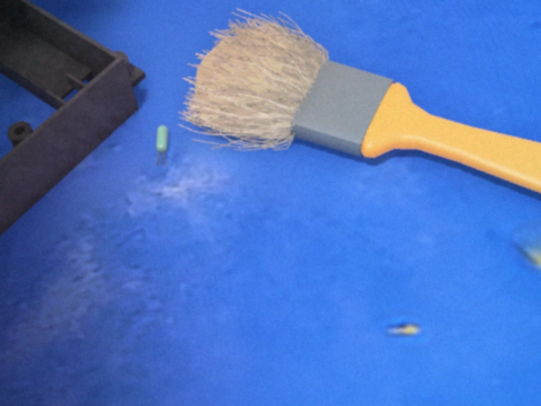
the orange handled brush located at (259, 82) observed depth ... 319 millimeters
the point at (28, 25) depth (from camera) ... 350 millimeters
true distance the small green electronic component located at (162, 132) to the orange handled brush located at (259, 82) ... 42 millimeters
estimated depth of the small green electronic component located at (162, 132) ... 328 millimeters
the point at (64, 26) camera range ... 328 millimeters
